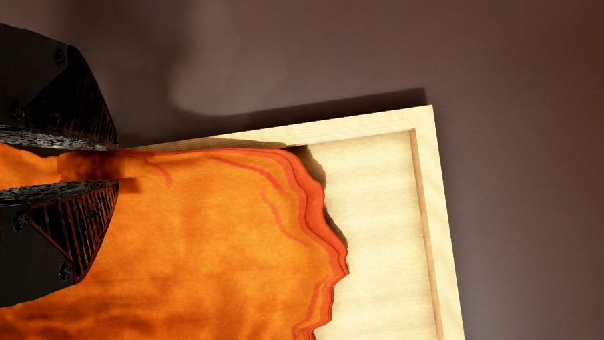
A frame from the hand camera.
Need depth of the spot at (x=86, y=182) from the camera. A rough figure will do.

18 centimeters

Guess how far the spot at (x=474, y=96) is from the lens. A rough figure will do.

24 centimeters

Give me the direct distance from the wooden tray at (x=442, y=295) to the spot at (x=354, y=240). A rough figure will do.

4 centimeters

How far back from the lens is the wooden tray at (x=442, y=295)? A rough figure will do.

21 centimeters

Could you tell me how far apart the spot at (x=314, y=60) and the spot at (x=474, y=96) really are? A rough figure will do.

7 centimeters

How far would I have to move to get from the spot at (x=79, y=290) to the spot at (x=153, y=25) in a straight line? A rough figure will do.

12 centimeters

